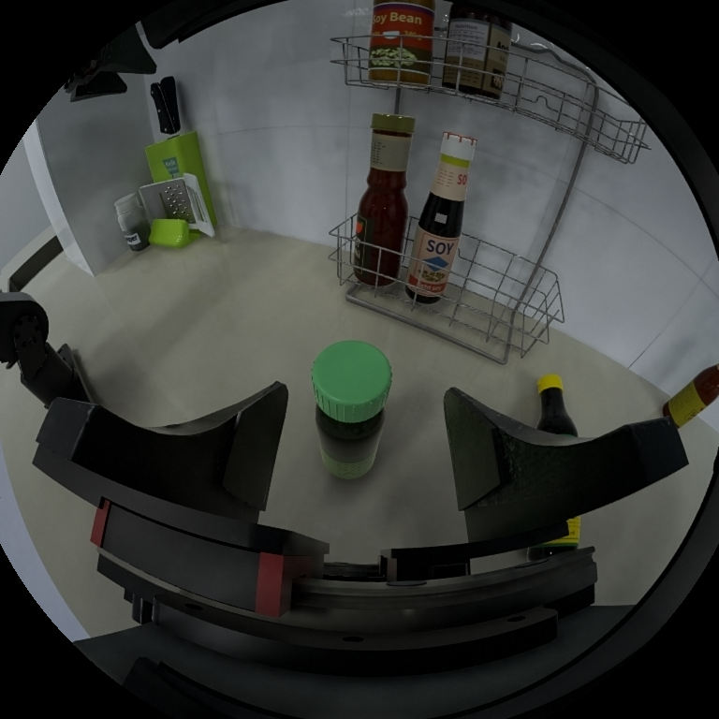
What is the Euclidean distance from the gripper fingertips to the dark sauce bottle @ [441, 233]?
About 7.1 inches straight-line.
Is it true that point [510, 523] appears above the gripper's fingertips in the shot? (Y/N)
N.
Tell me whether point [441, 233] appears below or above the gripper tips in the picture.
In the picture, point [441, 233] is above the gripper tips.
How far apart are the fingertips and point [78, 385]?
Close to 14.0 inches.
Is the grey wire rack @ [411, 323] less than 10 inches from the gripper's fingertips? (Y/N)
Y
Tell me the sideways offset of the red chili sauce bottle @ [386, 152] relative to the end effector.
Roughly 0.6 inches to the right for the red chili sauce bottle @ [386, 152].
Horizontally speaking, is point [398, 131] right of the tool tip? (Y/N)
Y
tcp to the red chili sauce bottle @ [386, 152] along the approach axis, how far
That'd be 7.8 inches.
